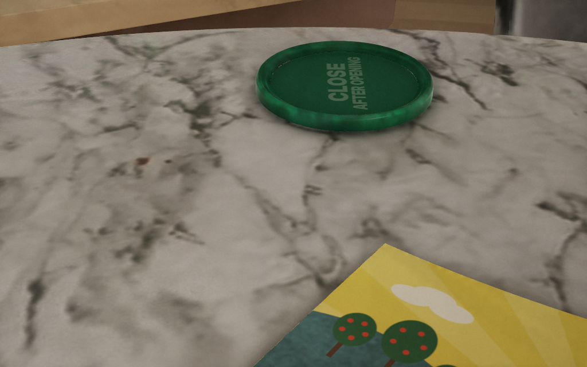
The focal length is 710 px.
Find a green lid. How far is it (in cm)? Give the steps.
Position in the image: (349, 86)
Opposite edges: (255, 86), (433, 86)
Apparent size = 433 - 255 = 178 px
Actual size ≈ 8.5 cm
Depth = focal length * actual size / apparent size = 710 * 8.5 / 178 = 33.9 cm
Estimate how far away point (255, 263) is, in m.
0.24
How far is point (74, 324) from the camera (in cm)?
21.6
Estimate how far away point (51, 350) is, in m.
0.21
